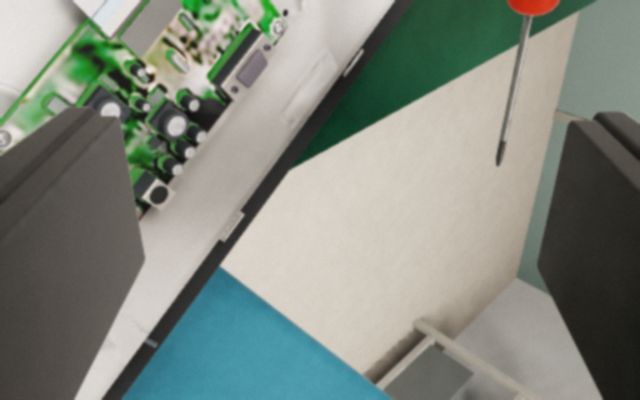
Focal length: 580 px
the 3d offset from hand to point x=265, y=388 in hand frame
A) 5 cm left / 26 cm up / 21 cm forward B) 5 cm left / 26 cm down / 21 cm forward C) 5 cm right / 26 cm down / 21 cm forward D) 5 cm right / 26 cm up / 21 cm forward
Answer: B
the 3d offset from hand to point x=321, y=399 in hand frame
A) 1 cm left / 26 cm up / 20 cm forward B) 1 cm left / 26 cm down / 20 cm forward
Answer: B
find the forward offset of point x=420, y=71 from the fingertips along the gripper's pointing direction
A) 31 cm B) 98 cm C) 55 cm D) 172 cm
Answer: A
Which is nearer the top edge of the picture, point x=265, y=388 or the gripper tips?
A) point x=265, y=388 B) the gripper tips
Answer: B
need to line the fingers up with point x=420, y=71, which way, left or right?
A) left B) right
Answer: B
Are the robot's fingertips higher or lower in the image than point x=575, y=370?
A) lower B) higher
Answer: B
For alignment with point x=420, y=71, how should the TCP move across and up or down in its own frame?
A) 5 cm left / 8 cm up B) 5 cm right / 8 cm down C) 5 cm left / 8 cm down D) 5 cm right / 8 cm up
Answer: B
